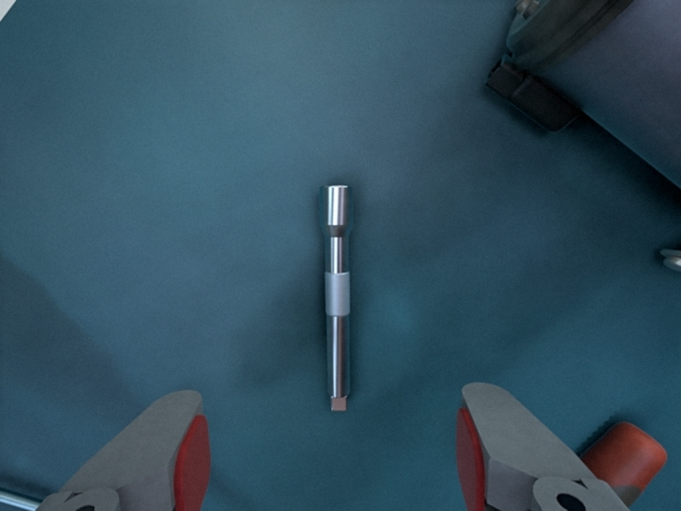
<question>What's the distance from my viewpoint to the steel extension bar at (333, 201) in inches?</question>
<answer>around 6.1 inches</answer>
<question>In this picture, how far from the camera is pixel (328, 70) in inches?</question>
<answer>around 6.3 inches</answer>
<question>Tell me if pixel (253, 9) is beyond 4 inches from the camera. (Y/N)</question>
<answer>Y</answer>
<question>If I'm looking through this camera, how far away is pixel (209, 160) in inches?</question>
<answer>around 6.6 inches</answer>
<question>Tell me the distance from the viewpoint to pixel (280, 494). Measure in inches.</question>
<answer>around 7.7 inches</answer>
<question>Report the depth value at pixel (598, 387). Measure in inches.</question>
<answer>around 7.3 inches</answer>
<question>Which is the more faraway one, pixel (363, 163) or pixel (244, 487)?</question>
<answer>pixel (244, 487)</answer>
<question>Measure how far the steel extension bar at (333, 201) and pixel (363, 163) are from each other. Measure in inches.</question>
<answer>around 1.2 inches</answer>
